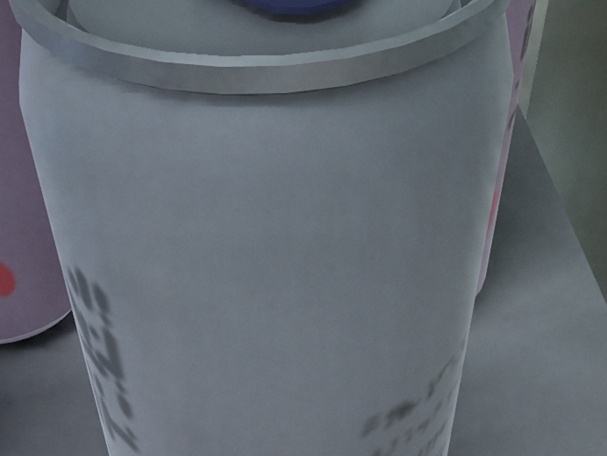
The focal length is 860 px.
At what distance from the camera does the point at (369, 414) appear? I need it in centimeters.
9.9 centimeters
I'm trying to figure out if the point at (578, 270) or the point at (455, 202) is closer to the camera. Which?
The point at (455, 202)
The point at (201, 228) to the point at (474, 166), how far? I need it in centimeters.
2.8 centimeters
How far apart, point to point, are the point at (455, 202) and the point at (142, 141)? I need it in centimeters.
3.1 centimeters
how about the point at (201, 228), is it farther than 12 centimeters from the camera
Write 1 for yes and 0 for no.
0
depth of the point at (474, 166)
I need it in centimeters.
8.5 centimeters
